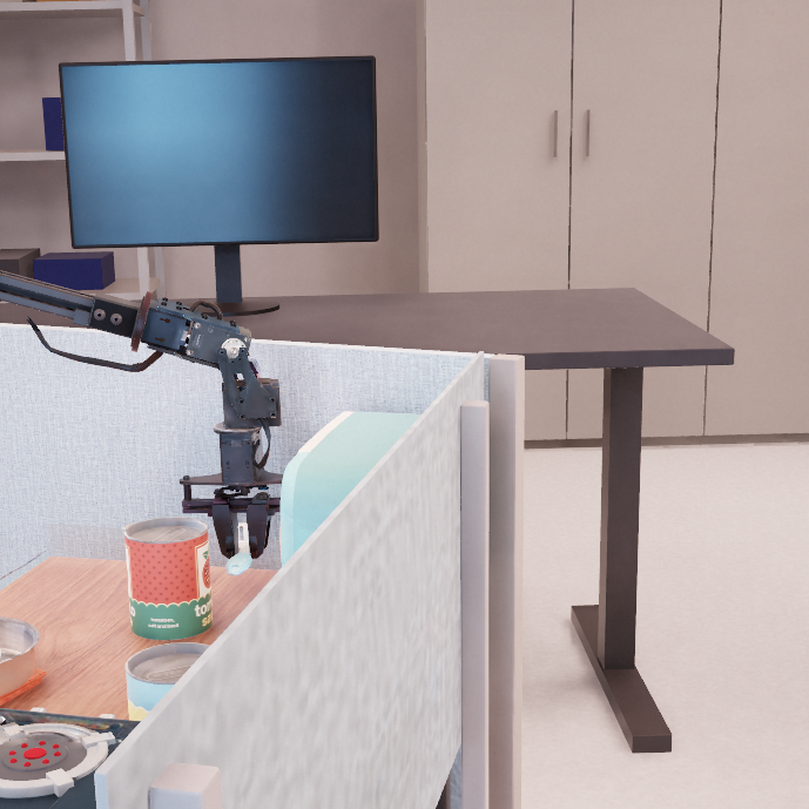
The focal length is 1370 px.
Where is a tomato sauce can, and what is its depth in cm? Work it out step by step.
Pixel: (169, 614)
Endpoints: (165, 517), (174, 639)
Apparent size = √((174 - 165)² + (639 - 517)²) = 122 px
Actual size ≈ 10.3 cm
Depth = focal length × actual size / apparent size = 1370 × 10.3 / 122 = 115.7 cm
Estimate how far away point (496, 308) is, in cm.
267.2
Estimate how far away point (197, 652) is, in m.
0.91
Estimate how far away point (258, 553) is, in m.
1.12
